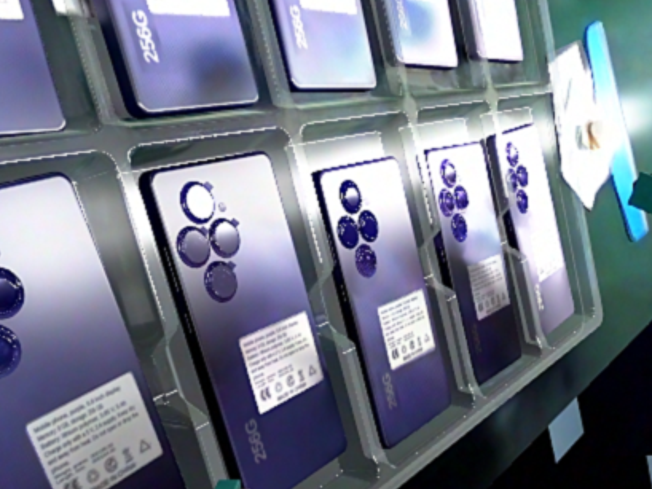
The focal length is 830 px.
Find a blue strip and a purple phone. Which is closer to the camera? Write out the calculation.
Blue strip: at (595, 59), depth ≈ 81.7 cm
Purple phone: at (271, 338), depth ≈ 40.8 cm
Compare the depths: 40.8 < 81.7
Closer: purple phone
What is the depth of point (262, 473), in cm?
39.8
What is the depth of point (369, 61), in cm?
49.0
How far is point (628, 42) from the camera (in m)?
0.92
